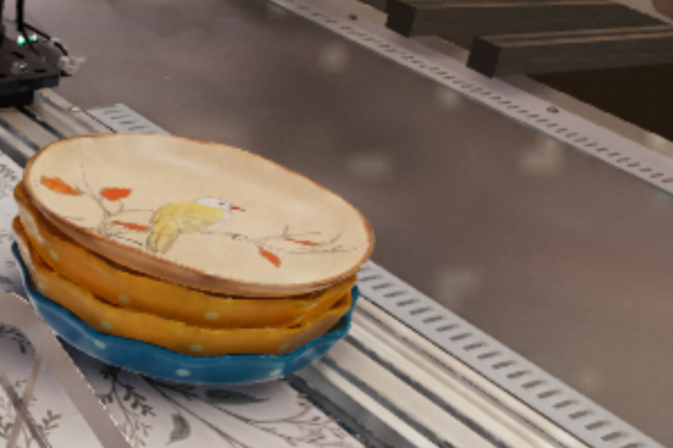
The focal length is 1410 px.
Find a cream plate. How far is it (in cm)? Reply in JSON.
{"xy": [156, 203], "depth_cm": 81.2}
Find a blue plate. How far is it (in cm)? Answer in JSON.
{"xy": [149, 365], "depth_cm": 72.8}
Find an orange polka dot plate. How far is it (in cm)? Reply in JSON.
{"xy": [154, 325], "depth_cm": 71.3}
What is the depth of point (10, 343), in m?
0.753
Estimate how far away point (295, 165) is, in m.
1.049
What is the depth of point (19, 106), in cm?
107.1
